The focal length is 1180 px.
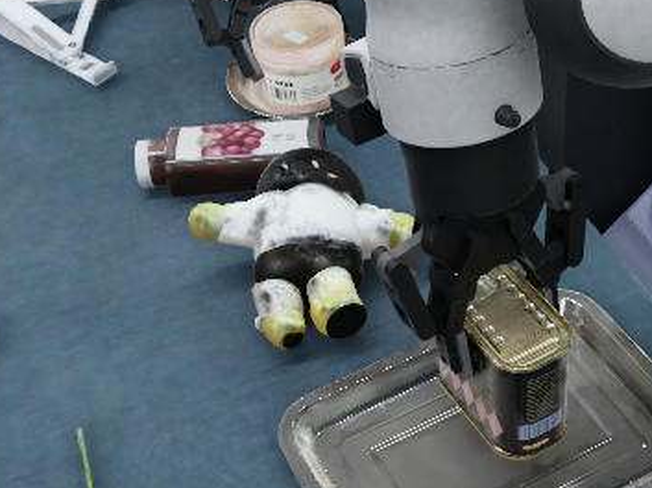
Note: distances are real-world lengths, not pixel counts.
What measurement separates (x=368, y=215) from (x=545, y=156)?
0.444m

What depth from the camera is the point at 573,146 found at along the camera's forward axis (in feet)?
4.037

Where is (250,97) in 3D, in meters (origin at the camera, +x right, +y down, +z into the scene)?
(-0.071, -0.138, 1.115)

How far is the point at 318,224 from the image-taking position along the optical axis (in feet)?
2.893

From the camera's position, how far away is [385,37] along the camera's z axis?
0.595 meters

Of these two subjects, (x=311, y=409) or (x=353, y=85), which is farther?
(x=311, y=409)

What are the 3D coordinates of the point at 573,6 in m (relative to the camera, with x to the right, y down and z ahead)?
(0.101, -0.097, 0.480)

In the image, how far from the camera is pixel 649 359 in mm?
819

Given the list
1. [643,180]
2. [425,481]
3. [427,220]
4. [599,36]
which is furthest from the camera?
[643,180]

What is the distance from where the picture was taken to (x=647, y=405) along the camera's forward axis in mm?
805

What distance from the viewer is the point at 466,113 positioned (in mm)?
597

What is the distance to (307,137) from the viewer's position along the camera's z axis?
3.276 ft

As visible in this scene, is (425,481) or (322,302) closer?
(425,481)

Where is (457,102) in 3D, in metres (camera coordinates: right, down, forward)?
(0.066, -0.071, 0.594)

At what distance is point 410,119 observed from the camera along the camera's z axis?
610mm

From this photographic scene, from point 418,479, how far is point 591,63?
374 millimetres

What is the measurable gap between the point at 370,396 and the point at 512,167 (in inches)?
10.35

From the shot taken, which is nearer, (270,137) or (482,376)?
(482,376)

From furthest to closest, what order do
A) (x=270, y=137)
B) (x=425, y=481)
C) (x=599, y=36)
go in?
1. (x=270, y=137)
2. (x=425, y=481)
3. (x=599, y=36)

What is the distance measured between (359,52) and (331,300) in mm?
246

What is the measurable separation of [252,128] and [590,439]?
1.317ft

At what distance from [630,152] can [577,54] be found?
791mm

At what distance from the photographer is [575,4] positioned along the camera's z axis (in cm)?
47.9
